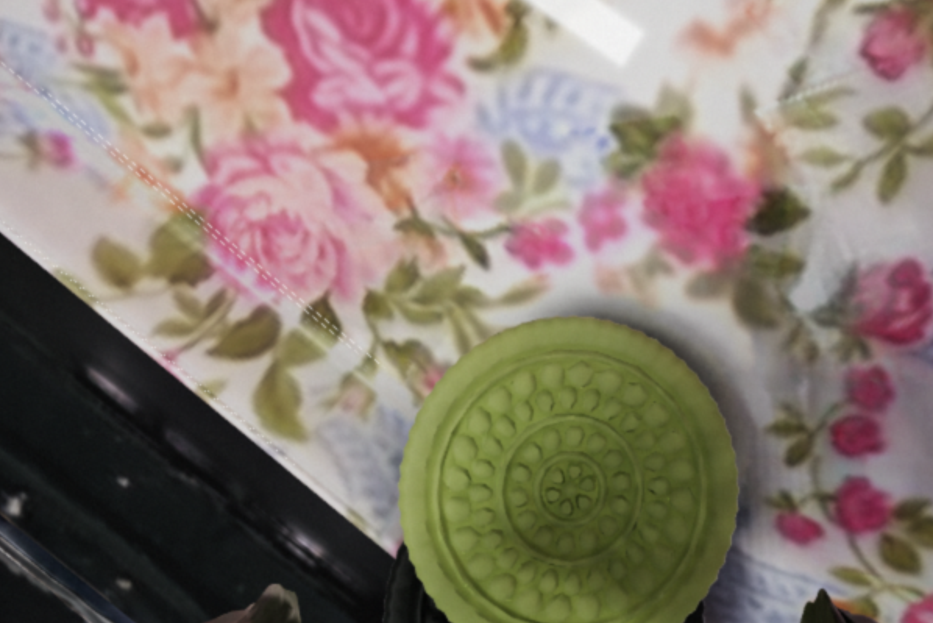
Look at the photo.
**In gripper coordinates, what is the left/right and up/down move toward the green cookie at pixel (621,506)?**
0.8 cm right and 2.0 cm down

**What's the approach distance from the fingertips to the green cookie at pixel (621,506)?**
2.4 cm

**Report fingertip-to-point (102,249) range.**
9.6 cm

